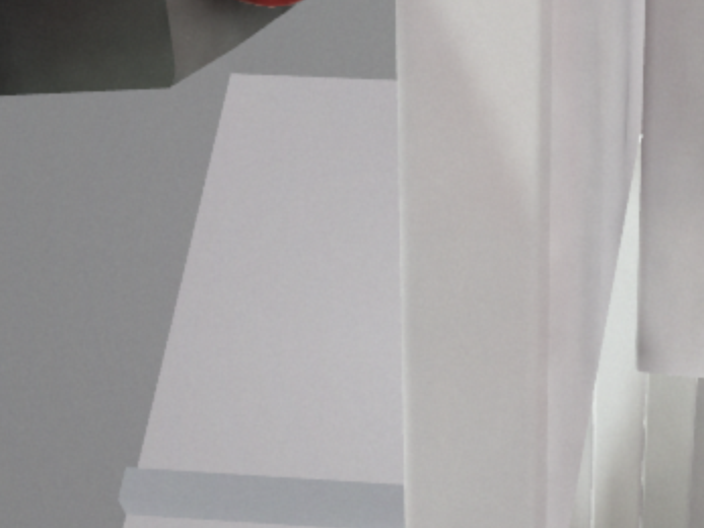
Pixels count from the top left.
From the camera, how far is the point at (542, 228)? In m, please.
0.102 m
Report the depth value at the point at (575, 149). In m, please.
0.118 m
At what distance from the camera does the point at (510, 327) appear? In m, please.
0.105 m
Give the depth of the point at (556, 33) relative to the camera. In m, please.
0.101 m
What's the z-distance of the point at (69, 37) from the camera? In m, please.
0.103 m
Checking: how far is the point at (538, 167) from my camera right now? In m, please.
0.100 m
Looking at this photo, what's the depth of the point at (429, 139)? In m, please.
0.101 m
